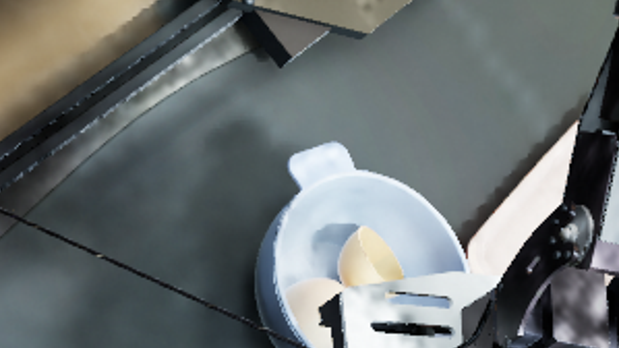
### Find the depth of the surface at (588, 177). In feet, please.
4.0 ft

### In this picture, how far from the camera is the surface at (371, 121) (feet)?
5.2 ft

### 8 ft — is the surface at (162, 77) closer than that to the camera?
Yep

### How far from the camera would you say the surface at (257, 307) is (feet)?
4.9 ft

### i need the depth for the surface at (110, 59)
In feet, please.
5.0 ft

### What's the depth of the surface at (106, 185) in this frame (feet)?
4.9 ft

